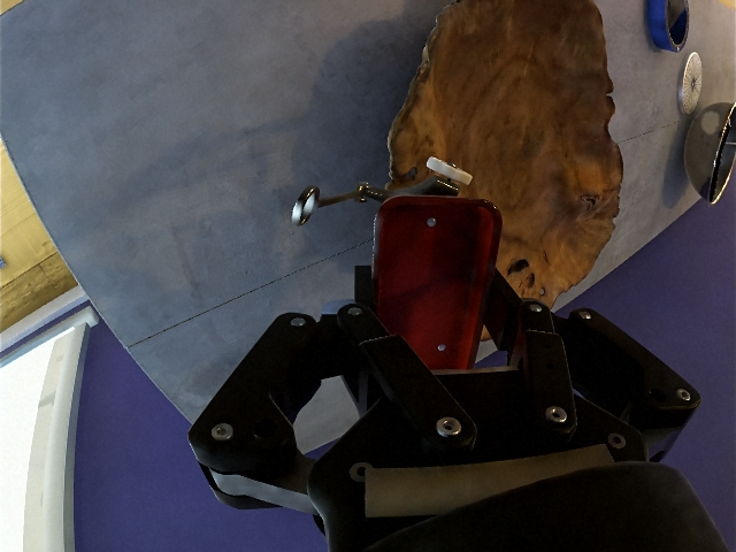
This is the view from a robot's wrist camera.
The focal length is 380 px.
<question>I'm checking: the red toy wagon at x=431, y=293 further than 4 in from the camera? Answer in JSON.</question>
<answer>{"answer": true}</answer>
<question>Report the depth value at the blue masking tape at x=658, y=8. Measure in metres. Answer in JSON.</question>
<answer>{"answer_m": 0.252}</answer>
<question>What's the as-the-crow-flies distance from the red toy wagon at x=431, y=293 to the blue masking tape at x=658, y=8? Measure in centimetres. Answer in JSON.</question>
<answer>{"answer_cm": 43.2}</answer>
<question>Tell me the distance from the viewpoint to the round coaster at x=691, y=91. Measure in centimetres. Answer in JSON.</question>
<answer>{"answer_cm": 37.6}</answer>
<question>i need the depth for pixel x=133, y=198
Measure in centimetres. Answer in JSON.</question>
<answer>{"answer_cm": 17.8}</answer>
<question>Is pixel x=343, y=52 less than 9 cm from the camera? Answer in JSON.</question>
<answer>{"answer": false}</answer>
